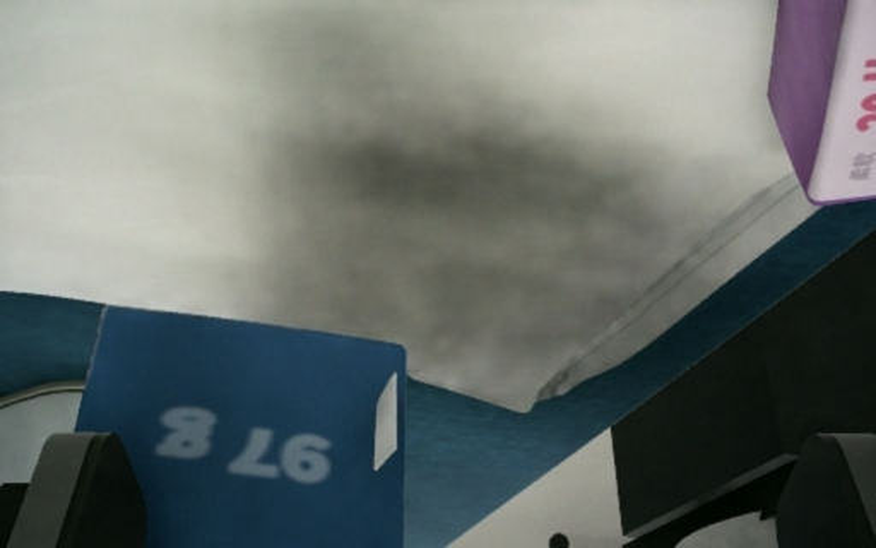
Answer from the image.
How far ahead along the tool axis is pixel (76, 206) from the TCP (metres)? Around 0.143 m
How far ahead along the tool axis is pixel (452, 288) from the TCP (metres)? Around 0.154 m
How far ahead along the tool axis is pixel (346, 271) from the TCP (metres)? Around 0.152 m
